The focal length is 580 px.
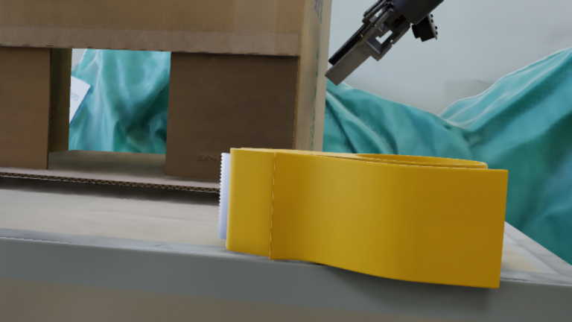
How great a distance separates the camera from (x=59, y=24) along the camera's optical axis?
65.5cm

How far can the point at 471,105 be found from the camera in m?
1.342

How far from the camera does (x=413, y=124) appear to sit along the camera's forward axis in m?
1.195

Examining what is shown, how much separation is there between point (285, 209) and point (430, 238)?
0.258ft

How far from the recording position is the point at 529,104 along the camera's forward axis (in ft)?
3.653

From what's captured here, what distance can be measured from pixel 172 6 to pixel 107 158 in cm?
33.6

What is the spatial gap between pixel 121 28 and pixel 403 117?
2.345ft

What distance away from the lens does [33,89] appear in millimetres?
672

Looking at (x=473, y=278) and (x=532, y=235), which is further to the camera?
(x=532, y=235)

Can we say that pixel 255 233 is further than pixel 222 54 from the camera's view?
No

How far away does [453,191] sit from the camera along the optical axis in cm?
27.3

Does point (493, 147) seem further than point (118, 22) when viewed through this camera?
Yes

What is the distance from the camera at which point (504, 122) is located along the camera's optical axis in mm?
1124

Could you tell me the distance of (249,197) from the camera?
0.321 meters

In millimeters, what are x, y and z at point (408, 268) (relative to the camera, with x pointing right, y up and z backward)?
(59, -52, -278)

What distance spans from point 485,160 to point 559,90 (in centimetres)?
19.2

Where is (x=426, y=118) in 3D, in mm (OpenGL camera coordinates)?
(286, 86, -1171)
